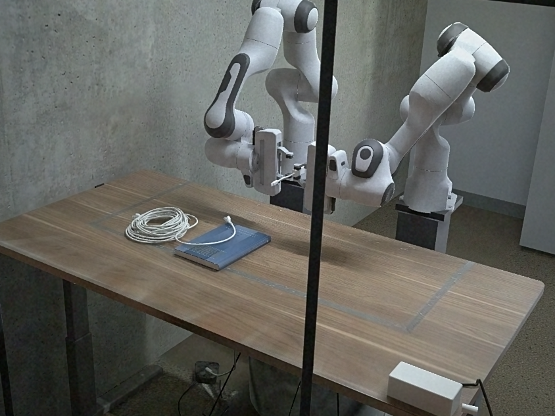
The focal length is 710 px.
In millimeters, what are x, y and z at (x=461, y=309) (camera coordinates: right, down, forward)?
(464, 255, 1769)

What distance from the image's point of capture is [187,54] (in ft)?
8.79

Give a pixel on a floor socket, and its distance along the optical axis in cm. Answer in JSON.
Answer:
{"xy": [204, 378], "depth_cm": 283.5}

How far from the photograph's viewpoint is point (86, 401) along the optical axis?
255.3 centimetres

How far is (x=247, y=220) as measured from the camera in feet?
7.33

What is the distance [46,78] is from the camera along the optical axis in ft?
7.12

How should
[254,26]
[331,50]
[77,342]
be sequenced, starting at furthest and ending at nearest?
[77,342] → [254,26] → [331,50]

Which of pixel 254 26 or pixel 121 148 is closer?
pixel 254 26

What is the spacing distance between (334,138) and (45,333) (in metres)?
1.97

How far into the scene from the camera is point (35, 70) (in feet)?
6.99

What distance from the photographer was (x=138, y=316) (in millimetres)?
2828

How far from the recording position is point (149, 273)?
188.5cm

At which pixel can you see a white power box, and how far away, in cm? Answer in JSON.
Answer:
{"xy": [431, 390], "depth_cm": 137.9}

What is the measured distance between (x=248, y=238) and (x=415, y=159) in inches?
24.97

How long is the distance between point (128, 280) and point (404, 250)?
79.6 cm

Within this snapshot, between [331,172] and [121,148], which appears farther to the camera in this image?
[121,148]

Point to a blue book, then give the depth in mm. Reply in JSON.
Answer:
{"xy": [227, 250], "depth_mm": 1983}

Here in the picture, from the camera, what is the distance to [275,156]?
2076 millimetres

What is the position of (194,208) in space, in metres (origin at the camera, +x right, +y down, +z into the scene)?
(-0.268, 0.002, 2.305)

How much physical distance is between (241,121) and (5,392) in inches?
40.26
